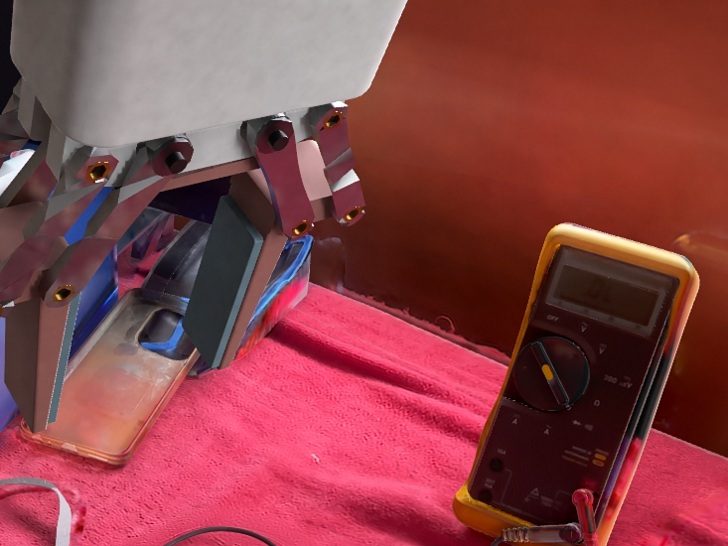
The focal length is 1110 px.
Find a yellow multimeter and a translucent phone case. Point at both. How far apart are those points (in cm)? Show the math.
Yellow multimeter: at (567, 455), depth ≈ 62.1 cm
Translucent phone case: at (101, 396), depth ≈ 74.1 cm
Gap across the image ≈ 28.1 cm
Depth gap = 74.1 - 62.1 = 12.0 cm
Distance = √(gap across the image² + depth gap²) = √(28.1² + 12.0²) = 30.6 cm
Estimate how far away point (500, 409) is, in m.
0.641
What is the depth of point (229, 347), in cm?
34.6
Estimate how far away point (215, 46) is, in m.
0.226
